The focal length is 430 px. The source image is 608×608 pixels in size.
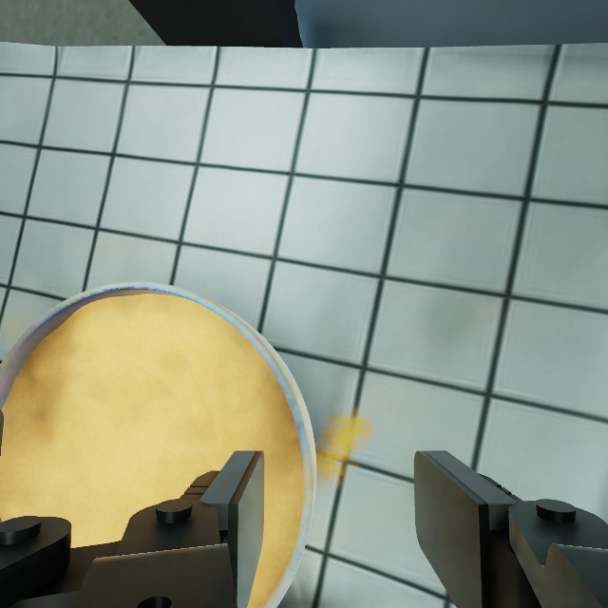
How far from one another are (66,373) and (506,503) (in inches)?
5.46

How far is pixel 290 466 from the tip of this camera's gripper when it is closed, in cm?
2.9

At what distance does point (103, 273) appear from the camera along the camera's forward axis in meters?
0.208

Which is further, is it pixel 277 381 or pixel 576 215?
pixel 576 215

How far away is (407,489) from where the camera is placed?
0.165 meters

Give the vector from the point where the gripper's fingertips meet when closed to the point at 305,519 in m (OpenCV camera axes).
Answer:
(-0.008, 0.013, 0.019)

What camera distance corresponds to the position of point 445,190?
0.170 meters

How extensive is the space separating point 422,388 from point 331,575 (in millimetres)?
83

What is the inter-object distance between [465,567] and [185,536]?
49mm

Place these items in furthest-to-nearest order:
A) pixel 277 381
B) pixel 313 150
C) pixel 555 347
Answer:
pixel 313 150 > pixel 555 347 > pixel 277 381

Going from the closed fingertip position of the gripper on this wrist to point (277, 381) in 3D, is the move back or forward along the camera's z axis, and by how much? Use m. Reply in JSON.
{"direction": "forward", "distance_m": 0.030}

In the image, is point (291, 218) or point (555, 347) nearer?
point (555, 347)

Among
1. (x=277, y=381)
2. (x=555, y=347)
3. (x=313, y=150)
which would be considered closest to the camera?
(x=277, y=381)

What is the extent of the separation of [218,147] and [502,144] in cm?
12.1

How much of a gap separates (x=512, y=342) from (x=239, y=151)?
14.0cm

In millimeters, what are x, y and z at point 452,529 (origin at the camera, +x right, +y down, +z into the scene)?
(27, 42, 78)

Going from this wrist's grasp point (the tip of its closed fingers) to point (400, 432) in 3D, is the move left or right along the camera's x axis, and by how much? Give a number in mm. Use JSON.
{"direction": "right", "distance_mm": 29}

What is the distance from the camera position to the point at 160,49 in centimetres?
21.0

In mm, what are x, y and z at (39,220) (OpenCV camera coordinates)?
(-138, -43, 221)

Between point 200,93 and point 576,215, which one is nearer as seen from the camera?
point 576,215

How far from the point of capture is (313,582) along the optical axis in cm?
17.1

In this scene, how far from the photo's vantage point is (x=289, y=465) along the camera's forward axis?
0.124 metres

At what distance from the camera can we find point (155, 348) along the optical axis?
0.142 metres

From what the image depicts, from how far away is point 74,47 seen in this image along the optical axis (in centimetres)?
22.5

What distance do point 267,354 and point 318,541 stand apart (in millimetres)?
97

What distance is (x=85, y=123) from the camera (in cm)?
21.9

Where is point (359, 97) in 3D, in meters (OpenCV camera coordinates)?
(0.024, -0.088, 0.182)
